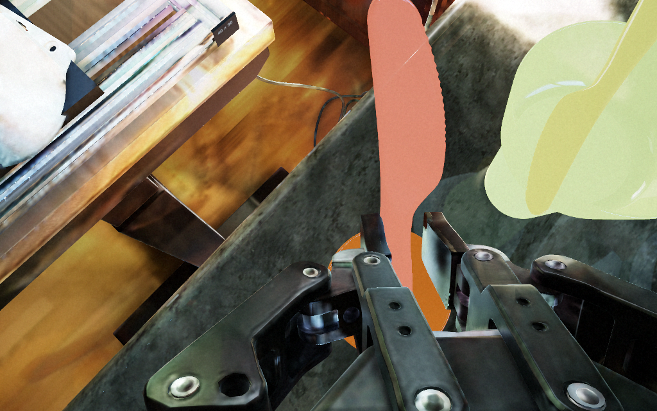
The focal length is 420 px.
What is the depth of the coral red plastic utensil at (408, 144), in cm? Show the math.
True span ≈ 2.1 cm
Edge pixels: (379, 146), (445, 142)
Span in the image = √((445 - 379)² + (146 - 142)²) = 66 px
Distance from the camera = focal length × true span / span in the image = 420 × 2.1 / 66 = 13.4 cm
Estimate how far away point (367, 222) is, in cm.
15.6
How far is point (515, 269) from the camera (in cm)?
12.8
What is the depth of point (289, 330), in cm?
11.9
